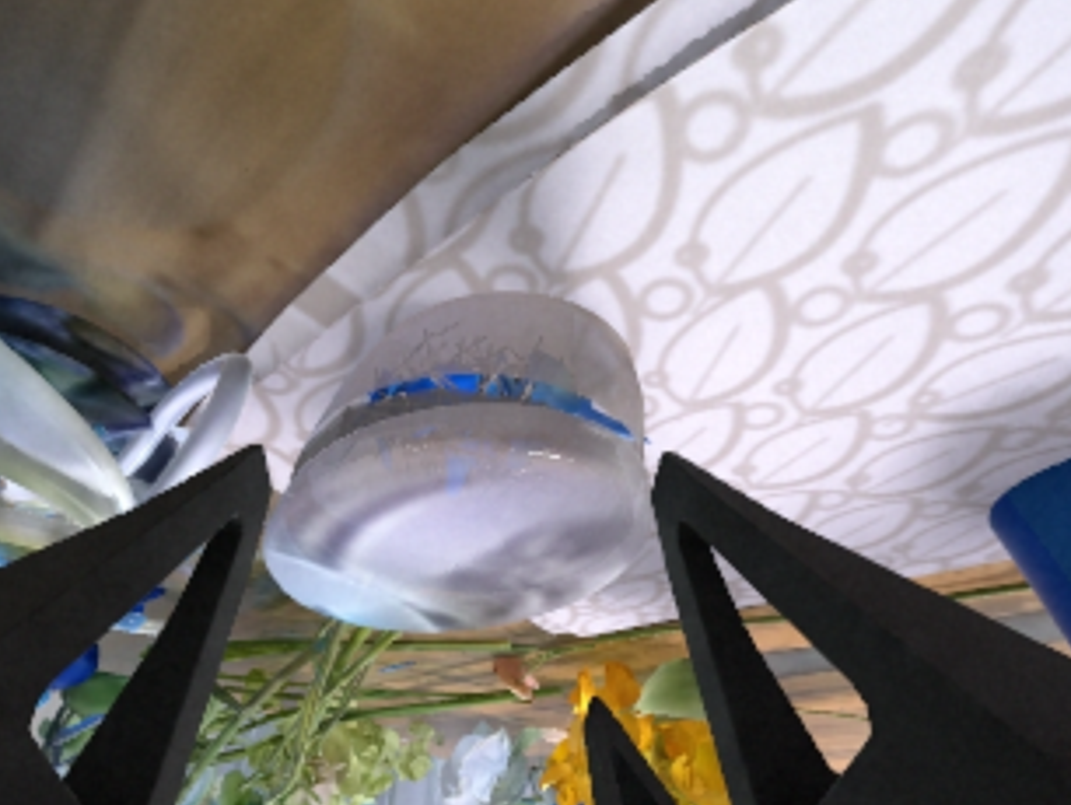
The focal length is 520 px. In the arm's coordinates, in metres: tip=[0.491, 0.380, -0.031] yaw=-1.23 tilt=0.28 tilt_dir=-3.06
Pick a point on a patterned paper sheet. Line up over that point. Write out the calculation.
Patterned paper sheet: at (663, 40)
Spot straight below the gripper: (477, 336)
Gap right in the image ≈ 0.032 m
Gap up in the image ≈ 0.077 m
Image right, in the arm's axes = (cos(yaw), sin(yaw)) = (cos(-1.23), sin(-1.23)) = (0.334, -0.942)
Image up, in the arm's axes = (-sin(yaw), cos(yaw)) = (0.942, 0.334)
Move = gap right × image right + gap up × image up = 0.032 × (0.334, -0.942) + 0.077 × (0.942, 0.334) = (0.083, -0.004) m
Target = tip + move = (0.491, 0.380) + (0.083, -0.004) = (0.574, 0.376) m
Length of the move = √(0.083² + (-0.004)²) = 0.083 m
Already lined up (within 0.02 m)? 0.083 ≥ 0.02, so no
